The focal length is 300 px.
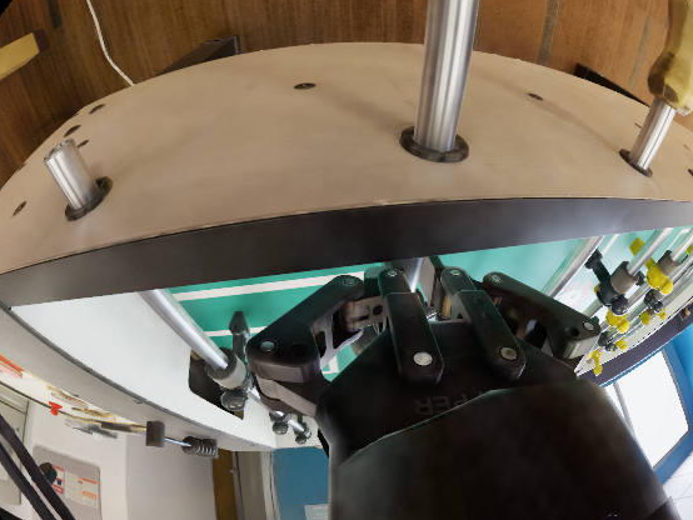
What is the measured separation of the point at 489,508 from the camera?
25 millimetres

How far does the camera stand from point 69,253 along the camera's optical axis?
74 mm

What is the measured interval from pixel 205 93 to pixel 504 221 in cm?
19.7

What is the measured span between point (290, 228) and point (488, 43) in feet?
3.418

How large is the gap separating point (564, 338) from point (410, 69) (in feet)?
0.654

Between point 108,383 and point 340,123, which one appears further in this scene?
point 108,383

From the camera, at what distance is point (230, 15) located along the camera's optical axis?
579mm

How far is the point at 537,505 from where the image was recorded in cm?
2.3

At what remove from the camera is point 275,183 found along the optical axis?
3.55 inches

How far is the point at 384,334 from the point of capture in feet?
0.314

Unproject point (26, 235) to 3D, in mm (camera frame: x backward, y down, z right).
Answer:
(-84, -13, -155)

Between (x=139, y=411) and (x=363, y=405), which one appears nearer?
(x=363, y=405)

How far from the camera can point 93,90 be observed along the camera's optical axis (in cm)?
60.7

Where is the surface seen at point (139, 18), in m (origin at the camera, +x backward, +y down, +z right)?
(-0.497, -0.687, -0.589)

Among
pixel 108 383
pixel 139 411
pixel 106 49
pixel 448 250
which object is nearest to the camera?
pixel 448 250

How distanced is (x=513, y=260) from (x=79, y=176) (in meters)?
0.383

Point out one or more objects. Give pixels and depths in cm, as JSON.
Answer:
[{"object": "foosball rod", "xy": [641, 151], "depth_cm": 10.6}, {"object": "black midfield rod", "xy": [619, 285], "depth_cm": 24.3}, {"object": "yellow midfield rod", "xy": [652, 280], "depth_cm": 28.2}]

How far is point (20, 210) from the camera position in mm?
100
